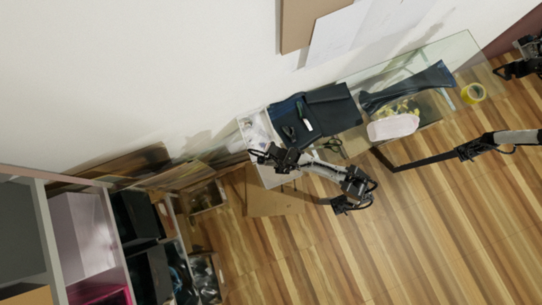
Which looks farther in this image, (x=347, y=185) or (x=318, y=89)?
(x=318, y=89)

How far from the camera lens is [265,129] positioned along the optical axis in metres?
1.35

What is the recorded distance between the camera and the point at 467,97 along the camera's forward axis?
4.369ft

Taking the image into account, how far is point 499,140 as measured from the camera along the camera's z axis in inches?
45.11

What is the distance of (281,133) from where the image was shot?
1322mm

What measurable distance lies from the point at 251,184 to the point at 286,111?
975 mm

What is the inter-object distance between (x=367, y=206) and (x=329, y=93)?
23.78 inches

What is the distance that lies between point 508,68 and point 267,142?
1.03 m

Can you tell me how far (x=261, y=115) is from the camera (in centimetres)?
136.5

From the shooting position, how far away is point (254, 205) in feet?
6.95

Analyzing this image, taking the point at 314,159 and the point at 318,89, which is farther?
the point at 318,89

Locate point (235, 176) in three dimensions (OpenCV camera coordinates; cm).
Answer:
(-30.4, 20.5, 220.1)

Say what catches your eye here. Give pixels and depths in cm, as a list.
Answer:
- white tray [258, 118]: 136.2 cm
- yellow tape roll [481, 93]: 134.5 cm
- pale pink bottle [376, 132]: 124.6 cm

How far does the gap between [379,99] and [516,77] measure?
20.60 inches

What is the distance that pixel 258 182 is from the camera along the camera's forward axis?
2.16 metres

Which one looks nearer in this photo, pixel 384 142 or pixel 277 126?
pixel 277 126

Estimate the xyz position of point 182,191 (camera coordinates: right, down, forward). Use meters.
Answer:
(-0.708, 0.311, 2.064)

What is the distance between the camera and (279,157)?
1.01 m
